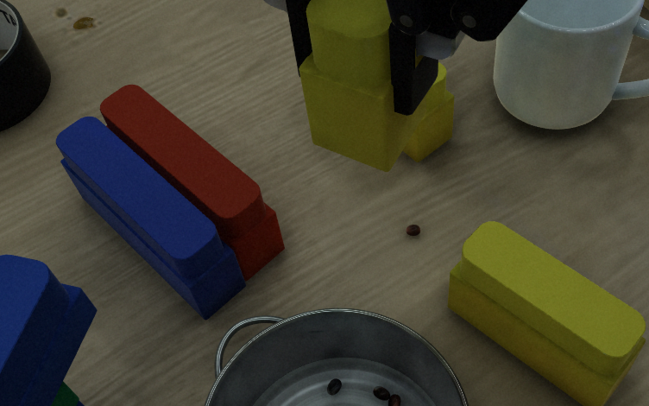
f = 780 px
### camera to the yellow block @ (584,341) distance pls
around 13.8 inches

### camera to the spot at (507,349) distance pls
around 16.2 inches

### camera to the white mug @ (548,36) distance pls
around 16.6 inches

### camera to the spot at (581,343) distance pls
around 13.9 inches

